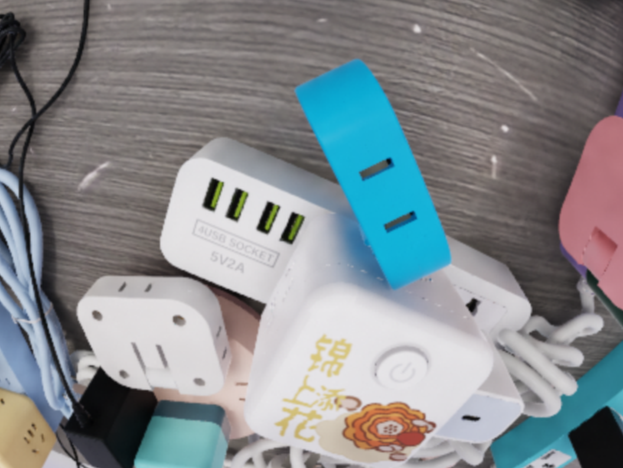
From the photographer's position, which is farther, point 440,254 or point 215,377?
point 215,377

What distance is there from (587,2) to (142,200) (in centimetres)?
22.3

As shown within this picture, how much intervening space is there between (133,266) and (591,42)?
247 mm

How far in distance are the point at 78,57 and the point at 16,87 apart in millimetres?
47

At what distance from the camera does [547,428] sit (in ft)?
0.695

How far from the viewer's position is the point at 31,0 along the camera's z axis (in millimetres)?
130

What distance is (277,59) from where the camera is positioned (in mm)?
143

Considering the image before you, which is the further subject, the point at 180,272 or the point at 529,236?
the point at 180,272

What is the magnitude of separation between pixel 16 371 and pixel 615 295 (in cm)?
33.9

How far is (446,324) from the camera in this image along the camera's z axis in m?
0.093

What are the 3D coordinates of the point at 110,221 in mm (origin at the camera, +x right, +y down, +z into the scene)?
(-102, -7, 181)

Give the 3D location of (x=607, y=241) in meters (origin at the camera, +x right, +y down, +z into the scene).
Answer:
(0.103, 0.002, 0.109)

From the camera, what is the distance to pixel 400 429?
10.1 centimetres

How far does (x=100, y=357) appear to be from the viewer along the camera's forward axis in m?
0.161

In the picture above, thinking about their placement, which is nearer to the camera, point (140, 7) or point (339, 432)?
point (339, 432)

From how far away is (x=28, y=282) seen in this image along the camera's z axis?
0.189m

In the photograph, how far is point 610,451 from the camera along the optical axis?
6.28 inches
